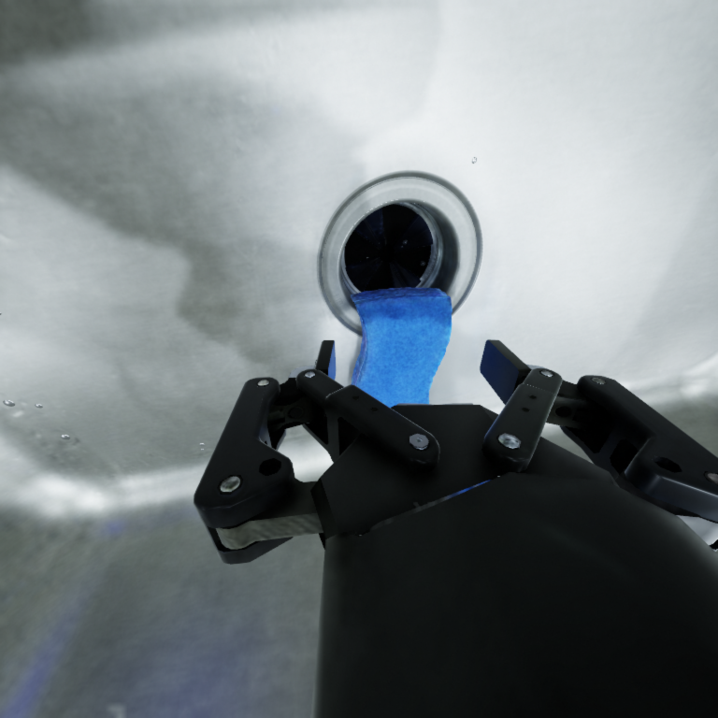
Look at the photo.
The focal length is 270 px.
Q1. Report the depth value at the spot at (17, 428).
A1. 22.3 cm

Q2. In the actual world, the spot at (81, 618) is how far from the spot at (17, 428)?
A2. 16.1 cm

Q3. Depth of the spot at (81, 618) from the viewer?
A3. 21.7 cm

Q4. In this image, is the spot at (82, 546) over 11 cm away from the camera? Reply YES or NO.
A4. YES

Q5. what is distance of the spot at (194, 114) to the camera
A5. 13.4 cm

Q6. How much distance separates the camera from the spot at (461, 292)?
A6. 21.6 cm

